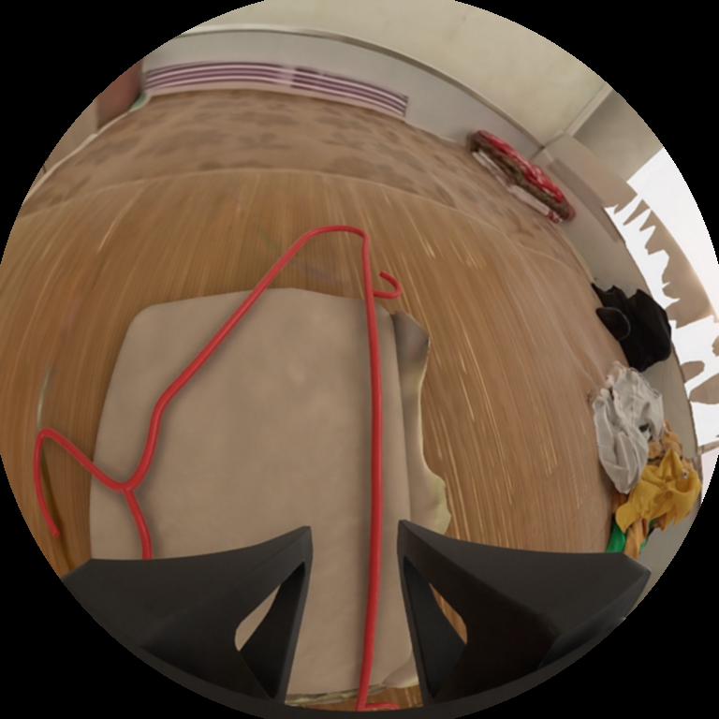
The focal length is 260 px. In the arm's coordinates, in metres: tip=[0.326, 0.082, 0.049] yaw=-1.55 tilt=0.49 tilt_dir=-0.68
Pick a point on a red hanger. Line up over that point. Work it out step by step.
Red hanger: pixel (130, 497)
Going straight down, the gripper lands at: (328, 518)
Offset right in the picture ≈ -0.110 m
Offset up in the picture ≈ -0.006 m, after correcting for the viewing angle (in raw pixels, the point is above the landing spot)
Picture right, in the arm's axes = (cos(yaw), sin(yaw)) = (cos(-1.55), sin(-1.55)) = (0.021, -1.000)
Picture up, in the arm's axes = (-sin(yaw), cos(yaw)) = (1.000, 0.021)
Move = offset right × picture right + offset up × picture up = -0.110 × (0.021, -1.000) + (-0.006) × (1.000, 0.021) = (-0.008, 0.110) m
Goal = tip + move = (0.326, 0.082) + (-0.008, 0.110) = (0.318, 0.192) m
Length of the move = √((-0.008)² + 0.110²) = 0.110 m
Lined up already (within 0.02 m)? 0.110 ≥ 0.02, so no
